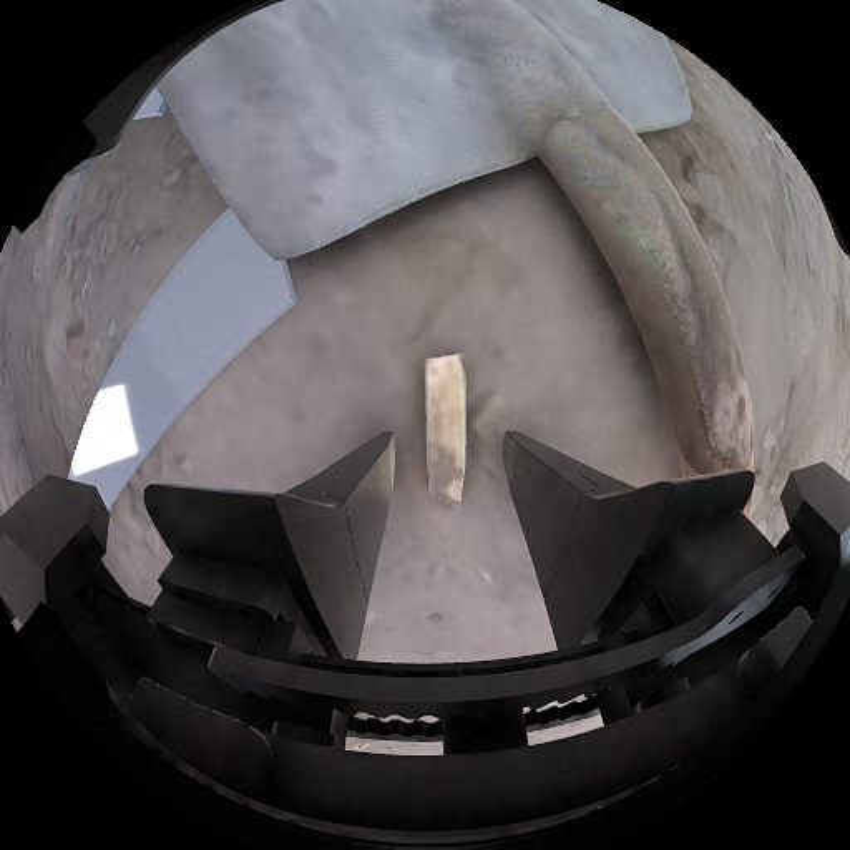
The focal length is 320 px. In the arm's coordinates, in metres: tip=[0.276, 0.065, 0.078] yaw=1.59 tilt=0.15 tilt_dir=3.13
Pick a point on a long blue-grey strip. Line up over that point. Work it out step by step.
Long blue-grey strip: at (190, 314)
Going straight down, the gripper lands at: (448, 442)
Offset right in the picture ≈ -0.099 m
Offset up in the picture ≈ 0.054 m
Picture right, in the arm's axes = (cos(yaw), sin(yaw)) = (cos(1.59), sin(1.59)) = (-0.019, 1.000)
Picture up, in the arm's axes = (-sin(yaw), cos(yaw)) = (-1.000, -0.019)
Move = offset right · picture right + offset up · picture up = -0.099 · (-0.019, 1.000) + 0.054 · (-1.000, -0.019) = (-0.052, -0.100) m
Target = tip + move = (0.276, 0.065) + (-0.052, -0.100) = (0.224, -0.035) m
Distance to move = √((-0.052)² + (-0.100)²) = 0.113 m
Lined up to begin with (within 0.02 m)? 0.113 ≥ 0.02, so no
